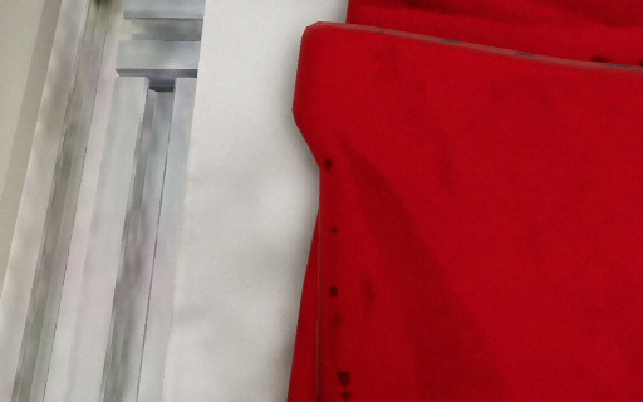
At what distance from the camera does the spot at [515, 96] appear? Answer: roughly 12.9 centimetres
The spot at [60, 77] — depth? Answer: roughly 18.8 centimetres
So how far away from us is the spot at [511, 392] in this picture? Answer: roughly 10.7 centimetres
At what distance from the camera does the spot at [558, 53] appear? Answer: roughly 13.5 centimetres
